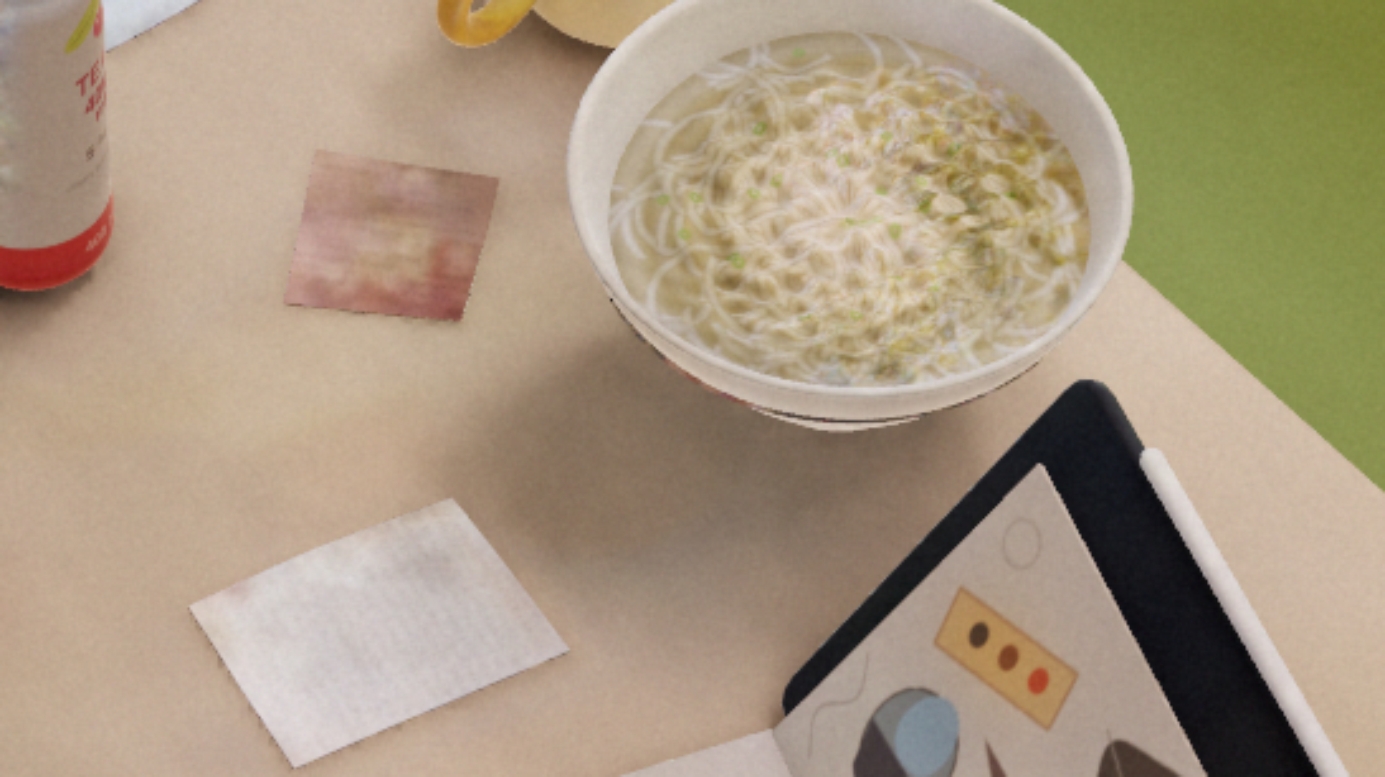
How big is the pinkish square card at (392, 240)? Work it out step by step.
Actual size ≈ 6.9 cm
Edges: (299, 226), (480, 255)
Size in the image = √((480 − 299)² + (255 − 226)²) = 183 px
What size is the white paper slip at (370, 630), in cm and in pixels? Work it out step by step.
Actual size ≈ 10.9 cm
Edges: (240, 686), (511, 570)
Size in the image = √((511 − 240)² + (686 − 570)²) = 295 px
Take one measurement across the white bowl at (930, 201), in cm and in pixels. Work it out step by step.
Actual size ≈ 20.1 cm
Edges: (572, 215), (1131, 215)
Size in the image = 1131 − 572 = 559 px
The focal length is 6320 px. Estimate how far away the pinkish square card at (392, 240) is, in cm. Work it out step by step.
Distance = focal length × actual size ÷ size in the image = 6320 × 6.9 ÷ 183 = 238.3 cm
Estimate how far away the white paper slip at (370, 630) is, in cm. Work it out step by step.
Distance = focal length × actual size ÷ size in the image = 6320 × 10.9 ÷ 295 = 233.5 cm
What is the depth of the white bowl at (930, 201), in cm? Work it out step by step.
Distance = focal length × actual size ÷ size in the image = 6320 × 20.1 ÷ 559 = 227.2 cm
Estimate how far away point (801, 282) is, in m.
2.27
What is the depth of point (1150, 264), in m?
2.75
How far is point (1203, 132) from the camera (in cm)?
279.9
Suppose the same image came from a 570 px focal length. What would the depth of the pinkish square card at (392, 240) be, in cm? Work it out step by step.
Distance = focal length × actual size ÷ size in the image = 570 × 6.9 ÷ 183 = 21.5 cm
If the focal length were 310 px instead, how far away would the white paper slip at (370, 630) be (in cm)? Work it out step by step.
Distance = focal length × actual size ÷ size in the image = 310 × 10.9 ÷ 295 = 11.5 cm
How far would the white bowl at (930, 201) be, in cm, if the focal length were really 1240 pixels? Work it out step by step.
Distance = focal length × actual size ÷ size in the image = 1240 × 20.1 ÷ 559 = 44.6 cm
